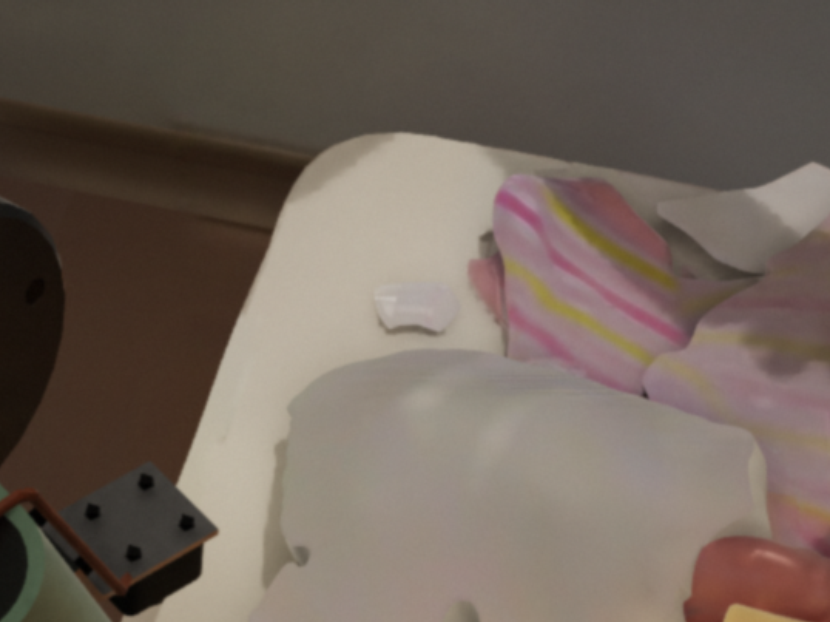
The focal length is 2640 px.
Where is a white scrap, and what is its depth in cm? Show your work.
Position in the image: (431, 300)
Edge pixels: (376, 307), (460, 307)
Span in pixels = 460 - 376 = 84 px
Actual span ~ 3.3 cm
Distance from the camera = focal length * actual span / span in pixels = 2640 * 3.3 / 84 = 103.7 cm
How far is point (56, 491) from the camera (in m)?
1.89
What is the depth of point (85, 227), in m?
2.04
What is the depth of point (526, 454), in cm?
90.9
